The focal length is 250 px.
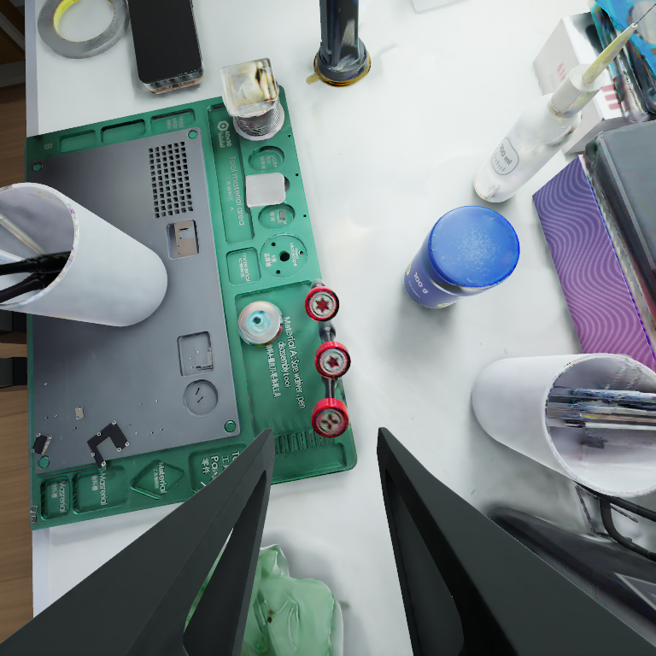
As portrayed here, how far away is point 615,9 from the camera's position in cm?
22.4

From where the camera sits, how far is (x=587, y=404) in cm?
17.6

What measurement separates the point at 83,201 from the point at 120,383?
195 mm

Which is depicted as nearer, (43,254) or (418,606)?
(418,606)

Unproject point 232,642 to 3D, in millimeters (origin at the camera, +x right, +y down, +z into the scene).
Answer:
(-24, 81, 64)

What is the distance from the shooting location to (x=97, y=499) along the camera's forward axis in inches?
8.71

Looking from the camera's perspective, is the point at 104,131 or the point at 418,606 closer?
the point at 418,606

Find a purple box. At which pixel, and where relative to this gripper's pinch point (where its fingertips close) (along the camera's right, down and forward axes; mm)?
(601,280), offset (235, -87, 108)

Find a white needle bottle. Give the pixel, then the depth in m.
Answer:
[495,179], 0.238 m

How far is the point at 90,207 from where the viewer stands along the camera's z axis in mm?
255

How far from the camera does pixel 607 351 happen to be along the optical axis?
0.217 metres

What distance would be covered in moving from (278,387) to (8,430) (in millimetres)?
1507

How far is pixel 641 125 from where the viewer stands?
0.652 feet

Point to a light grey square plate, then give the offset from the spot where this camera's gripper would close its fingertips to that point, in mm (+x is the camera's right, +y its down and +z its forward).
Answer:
(268,184), offset (-59, -193, 148)

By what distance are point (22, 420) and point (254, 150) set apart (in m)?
1.489

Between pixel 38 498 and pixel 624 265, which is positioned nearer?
pixel 624 265

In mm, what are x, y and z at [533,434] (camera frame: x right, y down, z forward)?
(134, 69, 162)

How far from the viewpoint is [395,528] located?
0.263 feet

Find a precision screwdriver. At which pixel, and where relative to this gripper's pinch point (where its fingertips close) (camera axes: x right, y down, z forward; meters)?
(335, 424), offset (0.005, 0.001, 0.018)

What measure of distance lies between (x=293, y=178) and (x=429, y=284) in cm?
17.3

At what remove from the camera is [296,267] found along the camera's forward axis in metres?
0.242
